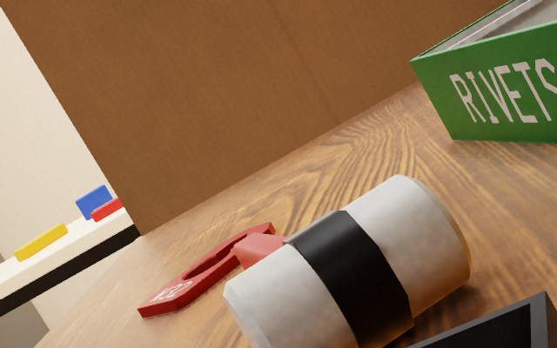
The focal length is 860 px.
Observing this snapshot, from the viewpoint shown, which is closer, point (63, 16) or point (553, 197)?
point (553, 197)

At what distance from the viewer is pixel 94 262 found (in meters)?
1.948

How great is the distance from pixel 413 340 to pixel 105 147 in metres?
0.717

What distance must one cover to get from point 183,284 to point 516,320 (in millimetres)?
329

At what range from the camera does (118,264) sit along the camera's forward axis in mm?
835

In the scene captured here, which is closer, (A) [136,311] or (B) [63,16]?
(A) [136,311]

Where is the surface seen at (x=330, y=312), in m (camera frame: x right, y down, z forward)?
(0.015, 0.041, 0.256)

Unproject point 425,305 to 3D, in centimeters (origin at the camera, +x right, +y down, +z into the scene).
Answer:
(4.6, 4.1, 27.1)

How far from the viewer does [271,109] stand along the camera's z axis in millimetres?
918

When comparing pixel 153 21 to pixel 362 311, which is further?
pixel 153 21

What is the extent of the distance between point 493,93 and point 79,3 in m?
0.604

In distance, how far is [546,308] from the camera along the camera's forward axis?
19.9cm

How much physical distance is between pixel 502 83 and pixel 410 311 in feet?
0.561

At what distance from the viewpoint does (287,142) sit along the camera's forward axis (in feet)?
3.028

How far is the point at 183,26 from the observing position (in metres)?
0.909

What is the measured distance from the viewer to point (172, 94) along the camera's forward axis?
92.3 cm

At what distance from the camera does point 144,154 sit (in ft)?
3.078
